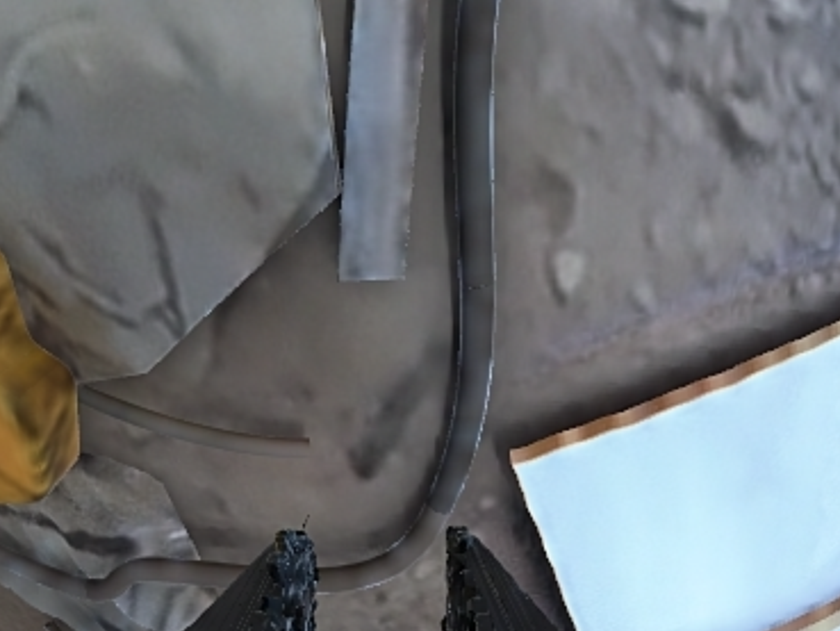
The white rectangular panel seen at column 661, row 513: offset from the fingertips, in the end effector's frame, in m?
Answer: It's 0.088 m right, 0.053 m down and 0.065 m forward.
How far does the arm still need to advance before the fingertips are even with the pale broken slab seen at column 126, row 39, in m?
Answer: Around 0.084 m forward.
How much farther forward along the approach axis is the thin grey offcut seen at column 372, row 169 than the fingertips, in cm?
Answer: 7.9 cm or so.
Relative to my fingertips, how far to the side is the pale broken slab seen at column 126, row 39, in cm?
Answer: It comes to 6.8 cm left.
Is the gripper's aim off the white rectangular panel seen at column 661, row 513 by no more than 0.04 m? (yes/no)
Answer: No
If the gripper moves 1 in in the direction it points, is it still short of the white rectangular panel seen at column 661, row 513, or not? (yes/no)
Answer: Yes
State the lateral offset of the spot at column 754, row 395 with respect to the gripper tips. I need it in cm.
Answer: It's 11.0 cm right.
